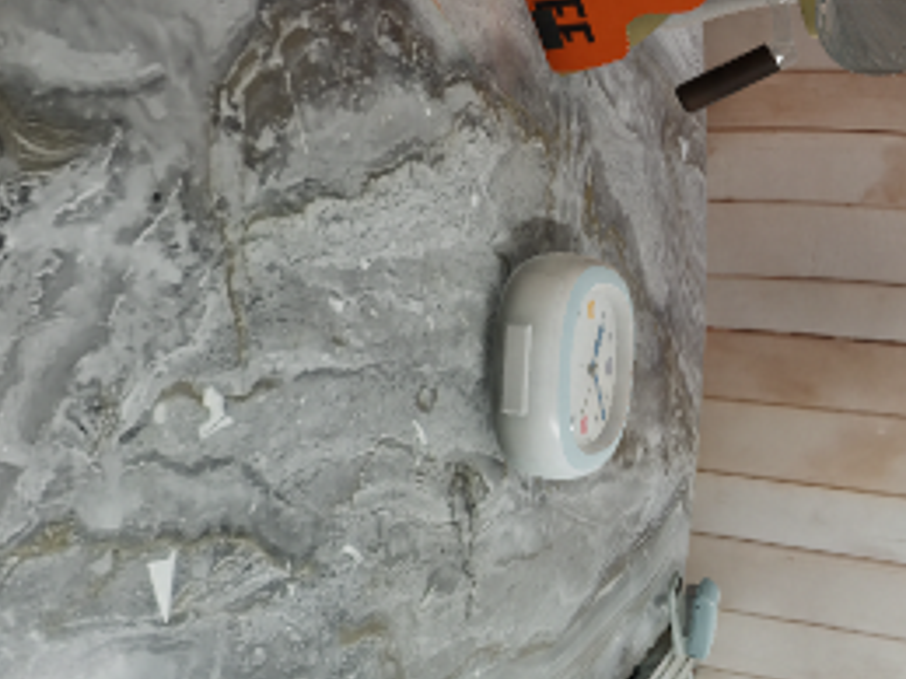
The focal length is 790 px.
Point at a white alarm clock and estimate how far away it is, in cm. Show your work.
Location: (561, 425)
Edges: (561, 252), (561, 478)
Size in the image = 478 - 252 = 226 px
Actual size ≈ 9.9 cm
Depth = focal length × actual size / size in the image = 790 × 9.9 / 226 = 34.6 cm
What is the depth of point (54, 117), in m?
0.156
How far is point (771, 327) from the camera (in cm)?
67.6
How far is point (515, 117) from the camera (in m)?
0.332
